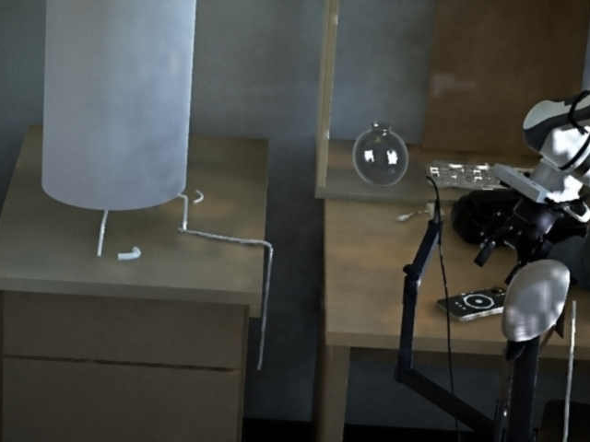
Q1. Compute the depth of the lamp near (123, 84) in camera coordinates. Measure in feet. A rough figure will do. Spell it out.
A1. thirteen feet

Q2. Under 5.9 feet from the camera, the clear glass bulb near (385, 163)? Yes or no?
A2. no

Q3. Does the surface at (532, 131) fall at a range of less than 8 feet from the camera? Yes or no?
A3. no

